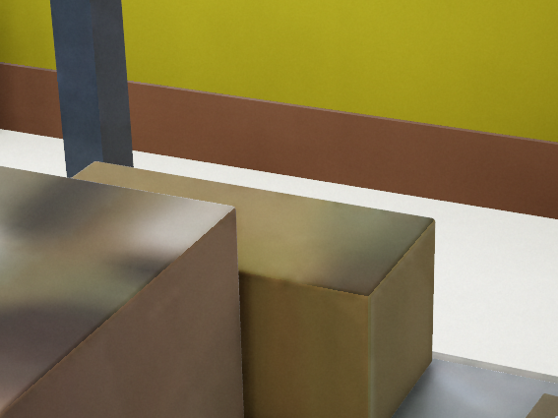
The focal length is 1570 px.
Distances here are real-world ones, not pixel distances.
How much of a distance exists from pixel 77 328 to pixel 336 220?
0.895ft

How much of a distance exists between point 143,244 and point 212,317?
0.225 feet

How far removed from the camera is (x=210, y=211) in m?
0.924

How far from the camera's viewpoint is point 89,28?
4.257 feet

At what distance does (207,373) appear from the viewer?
930 millimetres

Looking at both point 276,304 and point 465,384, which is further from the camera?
point 465,384

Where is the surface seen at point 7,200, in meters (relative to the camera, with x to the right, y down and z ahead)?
(-0.163, -0.005, 0.946)

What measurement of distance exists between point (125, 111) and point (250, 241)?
391mm

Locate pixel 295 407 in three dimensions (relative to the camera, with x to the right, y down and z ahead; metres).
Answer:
(0.011, 0.125, 0.986)

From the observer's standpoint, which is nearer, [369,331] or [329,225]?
[369,331]

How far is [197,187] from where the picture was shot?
3.546 feet

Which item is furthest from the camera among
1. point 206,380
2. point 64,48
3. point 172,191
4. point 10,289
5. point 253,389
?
point 64,48

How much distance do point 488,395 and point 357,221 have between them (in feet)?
0.475

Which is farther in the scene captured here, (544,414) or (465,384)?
(465,384)

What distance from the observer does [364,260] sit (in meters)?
0.974

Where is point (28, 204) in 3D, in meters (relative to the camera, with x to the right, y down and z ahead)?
(-0.150, -0.003, 0.940)

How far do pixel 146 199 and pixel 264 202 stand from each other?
0.133 metres

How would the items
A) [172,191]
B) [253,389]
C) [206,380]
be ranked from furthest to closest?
[172,191] → [253,389] → [206,380]

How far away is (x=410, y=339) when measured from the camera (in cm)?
101.9

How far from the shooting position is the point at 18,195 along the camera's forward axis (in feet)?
3.123

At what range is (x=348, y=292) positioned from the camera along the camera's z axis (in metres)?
0.936

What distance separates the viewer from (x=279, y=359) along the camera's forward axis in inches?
38.45

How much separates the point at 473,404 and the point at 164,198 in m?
0.251
